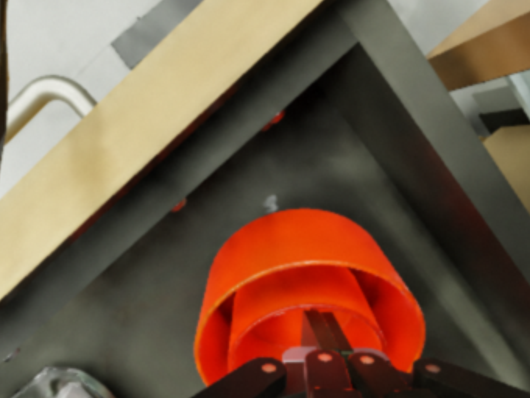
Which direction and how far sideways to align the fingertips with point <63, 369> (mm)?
Left by 123 millimetres.
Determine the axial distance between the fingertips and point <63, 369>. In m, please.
0.033 metres.
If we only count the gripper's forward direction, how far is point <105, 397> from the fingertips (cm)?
2.4 centimetres.
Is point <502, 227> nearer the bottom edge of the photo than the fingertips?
No.
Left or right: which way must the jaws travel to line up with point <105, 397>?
Left.
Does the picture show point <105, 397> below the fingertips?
Yes.
